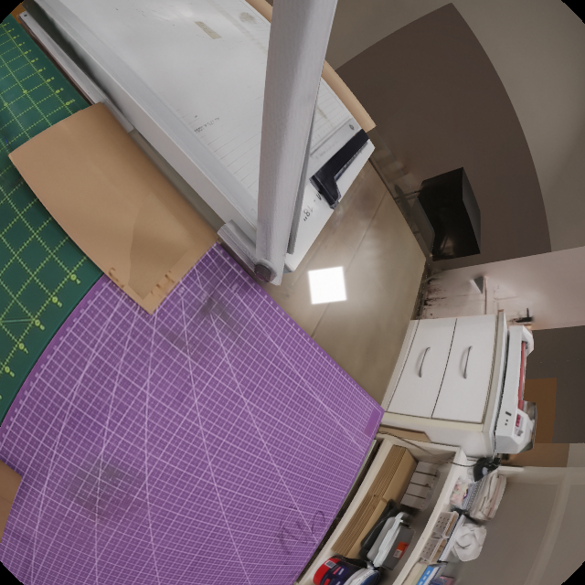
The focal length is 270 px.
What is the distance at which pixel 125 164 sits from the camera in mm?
207

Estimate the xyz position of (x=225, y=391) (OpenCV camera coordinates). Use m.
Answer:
(-0.067, 0.099, 0.256)

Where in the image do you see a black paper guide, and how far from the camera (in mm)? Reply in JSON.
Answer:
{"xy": [322, 176], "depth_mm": 310}

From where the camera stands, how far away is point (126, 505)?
16.8cm

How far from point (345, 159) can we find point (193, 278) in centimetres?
26.3

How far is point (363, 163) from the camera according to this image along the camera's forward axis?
40.5cm

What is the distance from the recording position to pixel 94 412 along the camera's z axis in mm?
173

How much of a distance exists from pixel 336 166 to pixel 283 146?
20.4 centimetres

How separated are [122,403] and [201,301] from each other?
122 mm

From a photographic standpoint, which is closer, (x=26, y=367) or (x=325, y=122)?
(x=26, y=367)

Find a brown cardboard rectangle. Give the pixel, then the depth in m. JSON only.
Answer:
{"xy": [151, 248], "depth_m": 0.223}

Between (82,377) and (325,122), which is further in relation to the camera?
(325,122)

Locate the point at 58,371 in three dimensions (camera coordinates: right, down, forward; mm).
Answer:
(-191, 64, 159)

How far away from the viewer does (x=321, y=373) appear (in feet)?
1.125

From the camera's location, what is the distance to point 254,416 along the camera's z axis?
27.3 centimetres

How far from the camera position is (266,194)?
0.195 metres

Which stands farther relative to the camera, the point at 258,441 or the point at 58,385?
the point at 258,441

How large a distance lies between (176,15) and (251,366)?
46.2 centimetres

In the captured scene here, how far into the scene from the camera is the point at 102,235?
0.193m
